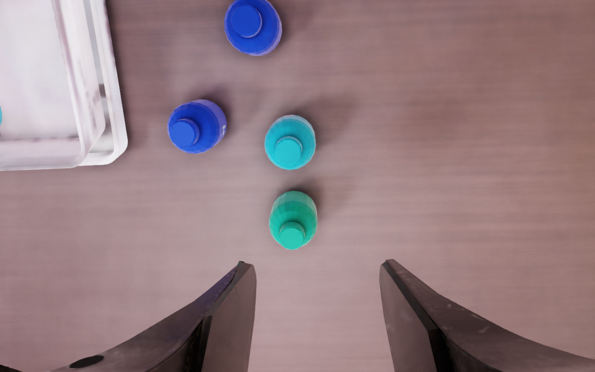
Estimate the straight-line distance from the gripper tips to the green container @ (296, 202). 3.0 inches in a straight line.
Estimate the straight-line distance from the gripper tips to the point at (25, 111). 7.4 inches in a straight line.
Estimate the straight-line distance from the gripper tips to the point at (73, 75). 5.5 inches in a straight line.
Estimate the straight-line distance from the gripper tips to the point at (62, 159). 5.6 inches in a straight line.
